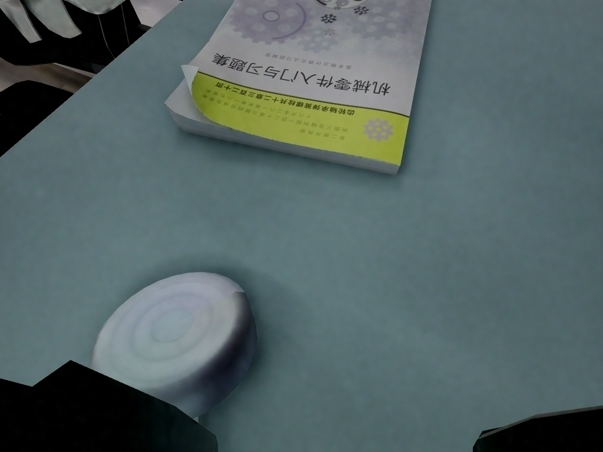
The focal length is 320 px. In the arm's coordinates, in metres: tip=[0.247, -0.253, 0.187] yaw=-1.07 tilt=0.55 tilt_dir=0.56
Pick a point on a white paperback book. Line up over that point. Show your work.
White paperback book: at (276, 70)
Spot straight below the gripper: (325, 401)
Offset right in the picture ≈ -0.033 m
Offset up in the picture ≈ 0.250 m
Picture right, in the arm's axes = (cos(yaw), sin(yaw)) = (cos(-1.07), sin(-1.07)) = (0.480, -0.877)
Picture up, in the arm's axes = (-sin(yaw), cos(yaw)) = (0.877, 0.480)
Move = offset right · picture right + offset up · picture up = -0.033 · (0.480, -0.877) + 0.250 · (0.877, 0.480) = (0.203, 0.149) m
Target = tip + move = (0.247, -0.253) + (0.203, 0.149) = (0.450, -0.104) m
Length of the move = √(0.203² + 0.149²) = 0.252 m
Already lined up (within 0.02 m)? 0.252 ≥ 0.02, so no
